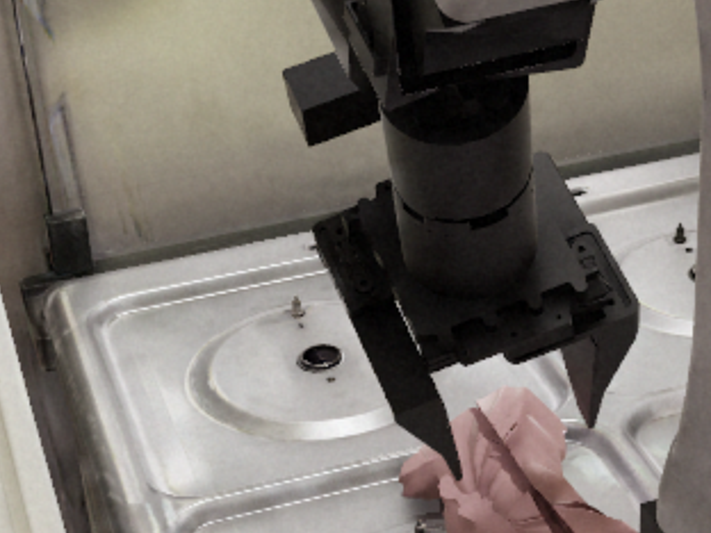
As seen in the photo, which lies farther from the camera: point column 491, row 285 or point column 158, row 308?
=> point column 158, row 308
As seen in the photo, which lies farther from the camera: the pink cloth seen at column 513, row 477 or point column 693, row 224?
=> point column 693, row 224
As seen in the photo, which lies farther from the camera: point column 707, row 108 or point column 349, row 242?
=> point column 349, row 242
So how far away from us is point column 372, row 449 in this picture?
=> 998 mm
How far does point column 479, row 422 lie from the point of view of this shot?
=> 924 mm
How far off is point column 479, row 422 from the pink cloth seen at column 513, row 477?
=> 54 mm
